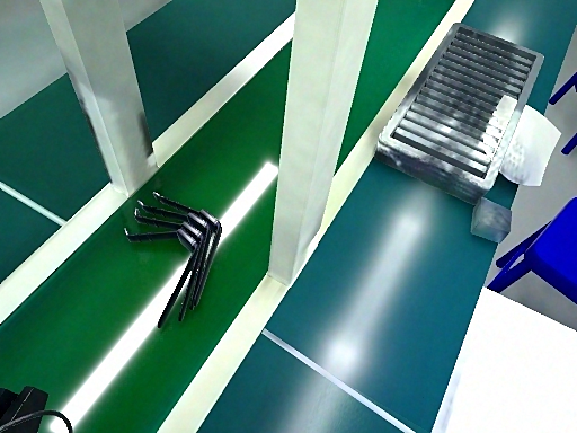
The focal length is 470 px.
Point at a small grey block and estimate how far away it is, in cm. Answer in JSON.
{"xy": [488, 214], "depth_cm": 75.7}
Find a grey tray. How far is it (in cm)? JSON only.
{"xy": [461, 95], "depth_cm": 90.1}
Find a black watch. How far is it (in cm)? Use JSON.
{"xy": [196, 220], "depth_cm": 70.2}
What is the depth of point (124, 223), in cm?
73.2
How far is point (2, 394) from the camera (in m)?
0.379
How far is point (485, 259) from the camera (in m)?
0.748
